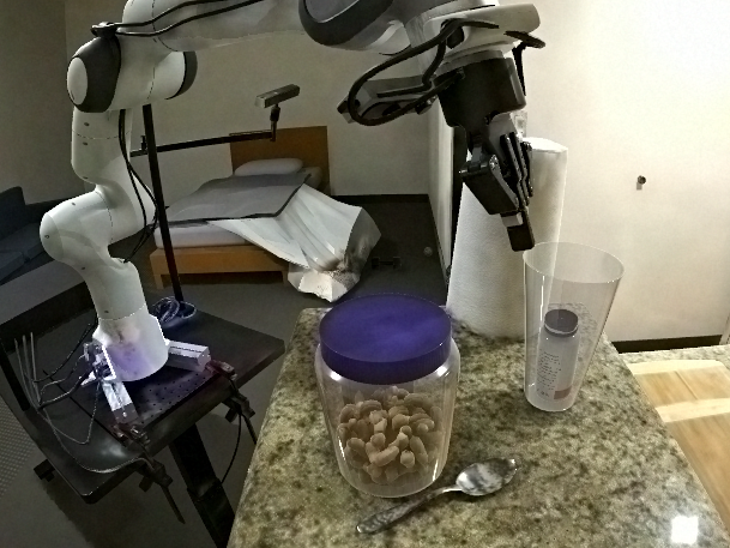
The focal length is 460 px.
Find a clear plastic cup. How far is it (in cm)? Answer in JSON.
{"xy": [571, 342], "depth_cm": 45.6}
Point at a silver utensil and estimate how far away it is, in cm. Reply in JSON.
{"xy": [492, 476], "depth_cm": 43.3}
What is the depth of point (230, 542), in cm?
35.9
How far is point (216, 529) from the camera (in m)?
1.021
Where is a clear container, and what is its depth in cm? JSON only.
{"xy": [402, 428], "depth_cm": 35.7}
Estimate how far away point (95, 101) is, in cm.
47.3
